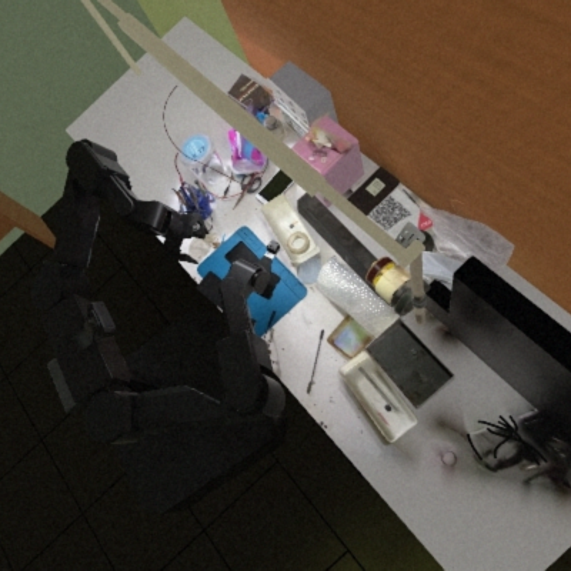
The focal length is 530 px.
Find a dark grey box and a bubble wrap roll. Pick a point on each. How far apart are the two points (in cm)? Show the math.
Dark grey box: pixel (406, 346), depth ≈ 128.4 cm
Bubble wrap roll: pixel (374, 310), depth ≈ 133.7 cm
Difference in the image plane ≈ 10.5 cm
Depth difference = 133.7 - 128.4 = 5.3 cm
Straight-line distance = sqrt(difference in the image plane^2 + depth difference^2) = sqrt(10.5^2 + 5.3^2) = 11.8 cm
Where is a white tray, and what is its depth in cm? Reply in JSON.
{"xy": [274, 214], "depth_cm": 157.7}
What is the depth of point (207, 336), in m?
2.085
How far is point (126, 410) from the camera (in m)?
1.201
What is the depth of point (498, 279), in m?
0.920
